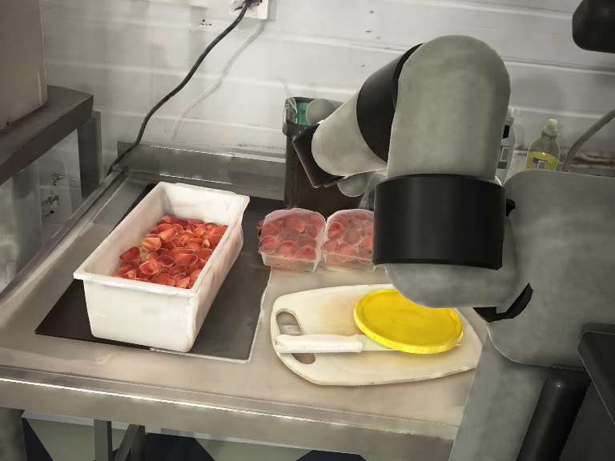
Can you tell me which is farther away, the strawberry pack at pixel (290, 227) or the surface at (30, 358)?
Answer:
The strawberry pack at pixel (290, 227), by depth.
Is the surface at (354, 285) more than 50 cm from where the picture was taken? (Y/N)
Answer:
Y
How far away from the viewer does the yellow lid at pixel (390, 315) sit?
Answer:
About 98.3 cm.
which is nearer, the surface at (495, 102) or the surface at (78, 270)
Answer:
It looks like the surface at (495, 102) is nearer.
